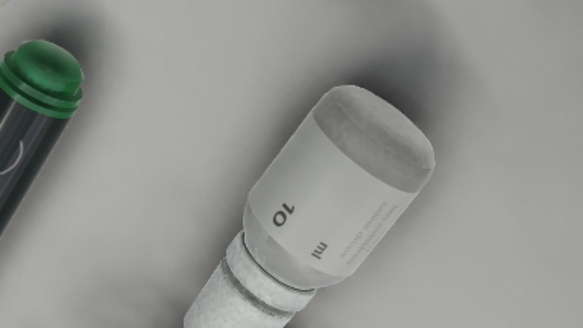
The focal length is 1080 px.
Question: how long is the thing, the white dropper bottle seen at (337, 214)
Answer in centimeters. Just the number.
Answer: 3.6

Question: Looking at the white dropper bottle seen at (337, 214), how wide is it in centimeters? Just the number.
Answer: 2.3

Question: How far does the camera sit from the white dropper bottle seen at (337, 214) in centimeters? Just the number.
Answer: 17.9

